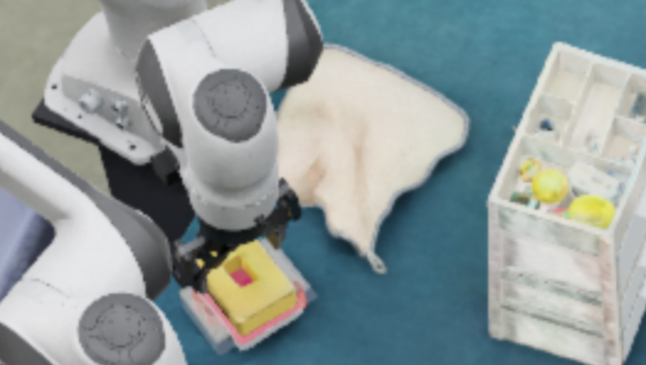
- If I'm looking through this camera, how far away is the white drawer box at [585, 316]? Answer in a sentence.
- The white drawer box at [585, 316] has a depth from the camera of 2.37 meters.
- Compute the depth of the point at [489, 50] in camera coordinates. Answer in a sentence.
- Seen from the camera, the point at [489, 50] lies at a depth of 2.70 meters.
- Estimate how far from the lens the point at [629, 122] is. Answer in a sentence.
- The distance from the camera to the point at [629, 122] comes out to 2.32 meters.
